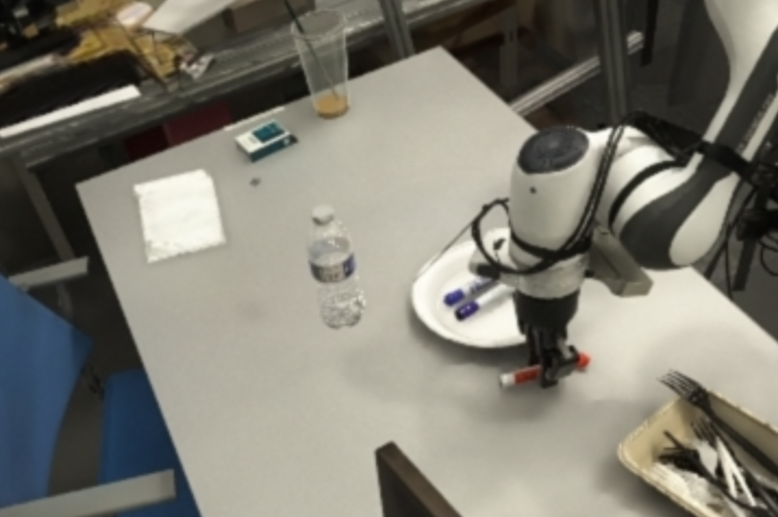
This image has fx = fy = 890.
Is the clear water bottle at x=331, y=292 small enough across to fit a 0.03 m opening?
nope
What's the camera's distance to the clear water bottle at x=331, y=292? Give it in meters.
1.24 m
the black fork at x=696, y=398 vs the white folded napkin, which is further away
the white folded napkin
